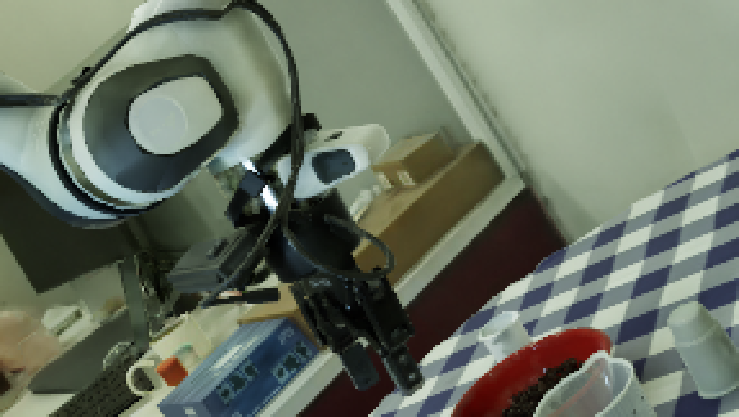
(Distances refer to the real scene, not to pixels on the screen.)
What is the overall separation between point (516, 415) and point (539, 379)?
0.046m

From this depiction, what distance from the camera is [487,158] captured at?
1808 mm

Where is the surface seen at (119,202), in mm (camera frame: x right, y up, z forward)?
(-177, 4, 792)

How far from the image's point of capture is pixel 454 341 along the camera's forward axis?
1.305 metres

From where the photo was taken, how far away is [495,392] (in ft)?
3.307

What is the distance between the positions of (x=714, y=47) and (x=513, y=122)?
1.305 feet

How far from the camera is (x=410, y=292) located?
1.641m

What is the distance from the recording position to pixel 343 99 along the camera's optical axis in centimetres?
198.7

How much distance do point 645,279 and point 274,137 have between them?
491 mm

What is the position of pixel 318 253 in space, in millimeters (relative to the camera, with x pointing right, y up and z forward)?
(-38, -34, 832)

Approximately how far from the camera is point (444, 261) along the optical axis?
168.8 cm

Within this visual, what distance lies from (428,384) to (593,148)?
61.8 centimetres

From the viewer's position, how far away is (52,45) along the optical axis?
2647 mm

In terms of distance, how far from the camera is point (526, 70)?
1.705 m
